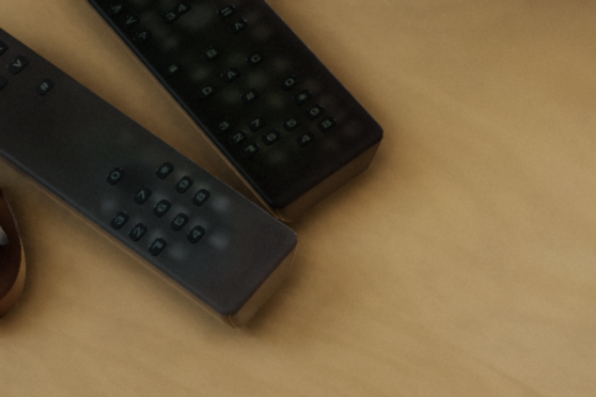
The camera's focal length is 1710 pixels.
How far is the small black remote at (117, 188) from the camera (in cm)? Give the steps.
Actual size ≈ 4.5 cm
Edge pixels: (91, 227), (155, 135)
Size in pixels = √((155 − 91)² + (227 − 135)²) = 112 px
Distance from the camera = focal length × actual size / size in pixels = 1710 × 4.5 / 112 = 68.7 cm
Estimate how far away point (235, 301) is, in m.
0.632
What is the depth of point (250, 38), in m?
0.687
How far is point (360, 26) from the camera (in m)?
0.722
